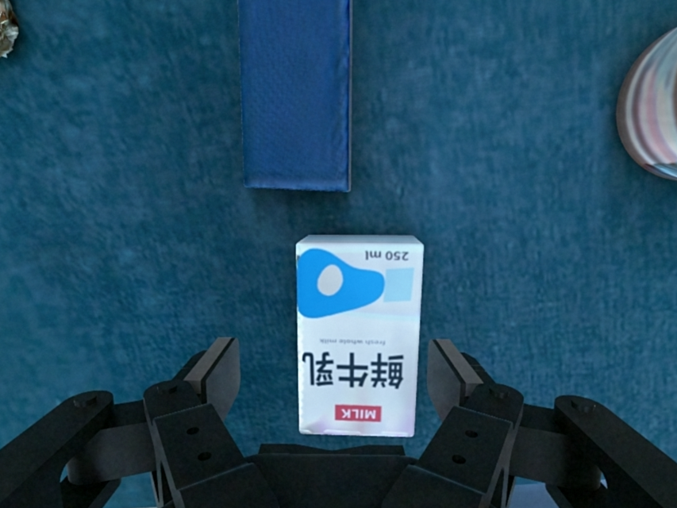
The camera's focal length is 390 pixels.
Can you tell how far the spot at 118,429 is from the camera? I need it in centimeters.
Answer:
9.5 centimeters
Tell me how far into the scene the spot at 607,48 sits, measured from the camera. I need it in centimeters.
Answer:
21.3 centimeters
which is deeper the striped jar near 654,90 or the spot at 271,305
Answer:
the spot at 271,305
How far away from the viewer does the spot at 672,179 sit? I need it in centimeters.
Answer:
22.0 centimeters
How far is the spot at 104,274 from me, looking through this camera? I need it in centimeters.
Answer:
25.1 centimeters
Depth reading at the spot at 199,254? I need it in centimeters.
Answer:
24.5 centimeters
